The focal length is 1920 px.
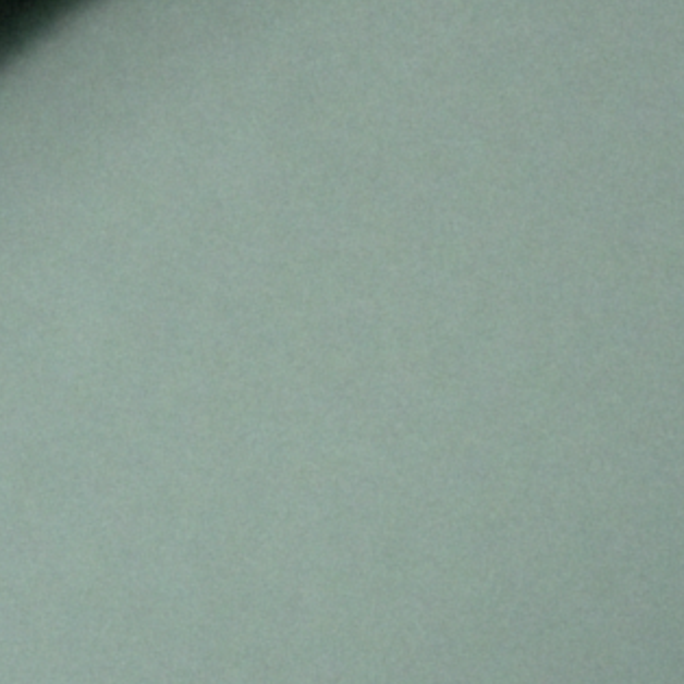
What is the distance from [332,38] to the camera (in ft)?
0.546

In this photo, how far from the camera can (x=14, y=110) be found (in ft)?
0.542

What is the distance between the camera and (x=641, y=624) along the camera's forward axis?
0.153 meters

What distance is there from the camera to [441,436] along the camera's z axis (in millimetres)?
157

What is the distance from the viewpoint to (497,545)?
155 millimetres

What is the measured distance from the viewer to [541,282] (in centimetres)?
16.1

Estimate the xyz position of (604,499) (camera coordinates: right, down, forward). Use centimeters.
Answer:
(2.1, 1.3, 15.6)

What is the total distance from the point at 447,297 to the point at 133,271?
2.6cm

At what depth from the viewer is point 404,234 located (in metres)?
0.162

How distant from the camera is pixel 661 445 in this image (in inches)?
6.17

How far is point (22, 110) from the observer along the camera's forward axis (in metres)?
0.165

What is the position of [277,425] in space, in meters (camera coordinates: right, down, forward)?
(-0.005, 0.007, 0.158)

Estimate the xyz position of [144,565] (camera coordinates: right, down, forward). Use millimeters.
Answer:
(-16, 18, 155)

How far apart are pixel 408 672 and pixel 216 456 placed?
24 mm
